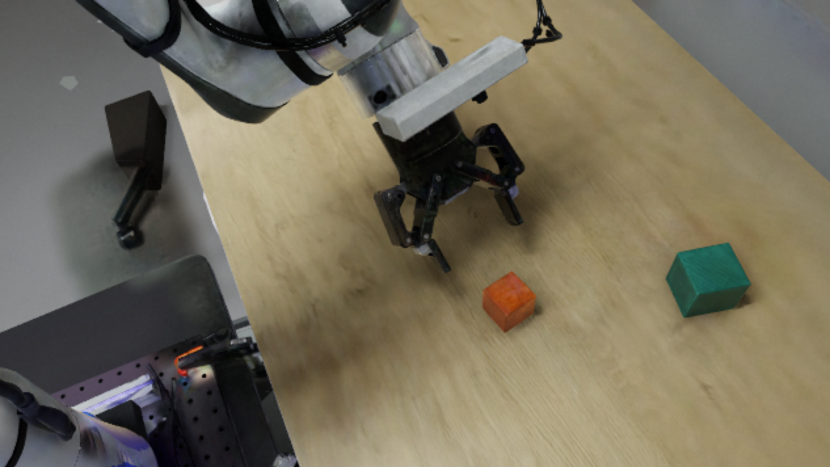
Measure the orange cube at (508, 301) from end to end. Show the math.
Actual size ≈ 5.3 cm
Opposite edges: (492, 283), (524, 319)
Size in pixels = √((524 − 492)² + (319 − 283)²) = 48 px
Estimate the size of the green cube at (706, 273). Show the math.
Actual size ≈ 6.6 cm
Opposite edges: (701, 248), (714, 311)
Size in pixels = √((714 − 701)² + (311 − 248)²) = 64 px
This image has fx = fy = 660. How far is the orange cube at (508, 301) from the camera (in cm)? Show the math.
Distance from the camera = focal length × actual size / size in pixels = 660 × 5.3 / 48 = 72.9 cm
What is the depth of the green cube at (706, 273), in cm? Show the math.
Distance from the camera = focal length × actual size / size in pixels = 660 × 6.6 / 64 = 68.1 cm
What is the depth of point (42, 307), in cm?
197.2
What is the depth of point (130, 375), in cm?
83.6
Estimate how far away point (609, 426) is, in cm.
62.9
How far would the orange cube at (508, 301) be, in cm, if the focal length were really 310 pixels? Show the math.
Distance from the camera = focal length × actual size / size in pixels = 310 × 5.3 / 48 = 34.2 cm
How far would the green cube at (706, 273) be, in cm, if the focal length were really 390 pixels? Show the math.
Distance from the camera = focal length × actual size / size in pixels = 390 × 6.6 / 64 = 40.2 cm
